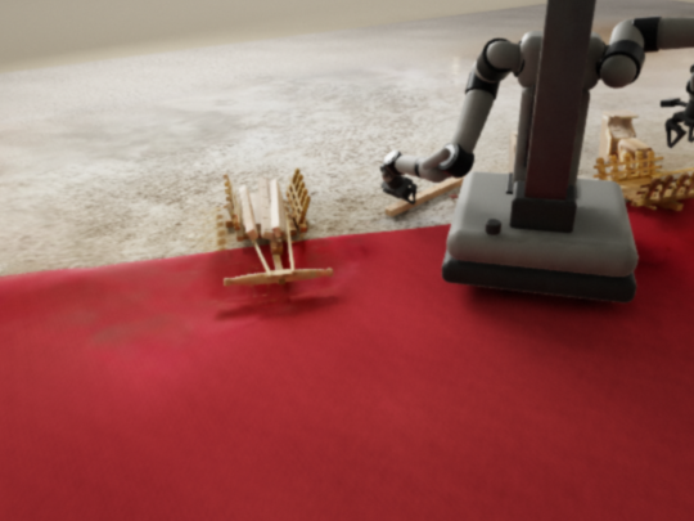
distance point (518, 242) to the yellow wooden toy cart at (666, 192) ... 87 centimeters
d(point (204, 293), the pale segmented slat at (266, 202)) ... 43 centimeters
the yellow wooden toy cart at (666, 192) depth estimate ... 222 centimeters
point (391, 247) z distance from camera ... 202 centimeters
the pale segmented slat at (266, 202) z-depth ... 210 centimeters
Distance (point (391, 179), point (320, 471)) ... 112 centimeters
